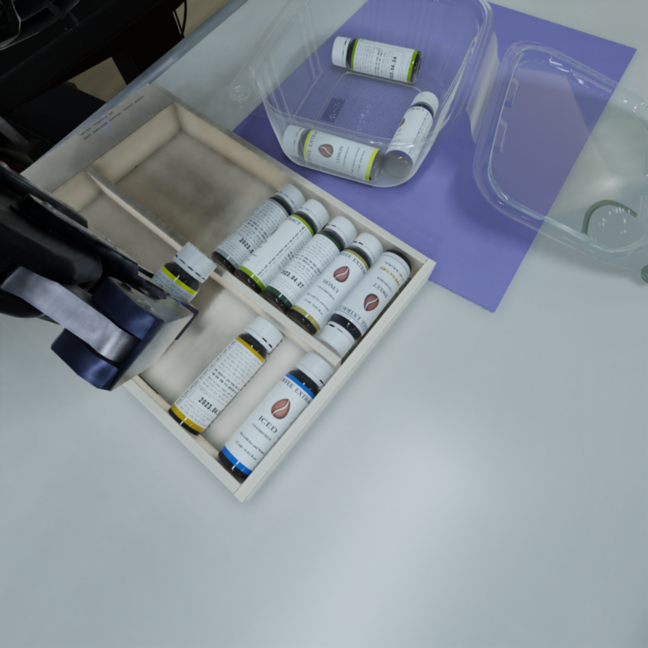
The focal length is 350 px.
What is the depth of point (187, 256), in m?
0.195
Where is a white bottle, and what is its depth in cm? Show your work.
Location: (402, 69)
Endpoints: (347, 53), (419, 67)
Size in pixels = √((419 − 347)² + (67 − 53)²) = 73 px
Physical size ≈ 6.6 cm
Depth = focal length × physical size ÷ size in pixels = 350 × 6.6 ÷ 73 = 31.6 cm
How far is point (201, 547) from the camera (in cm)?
19.5
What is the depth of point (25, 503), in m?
0.205
